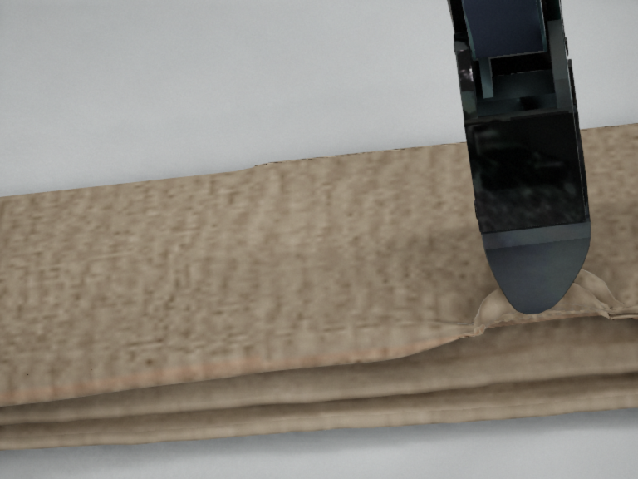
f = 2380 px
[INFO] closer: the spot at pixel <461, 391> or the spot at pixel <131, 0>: spot at pixel <461, 391>
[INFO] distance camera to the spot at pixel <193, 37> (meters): 0.765
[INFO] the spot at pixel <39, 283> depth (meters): 0.691
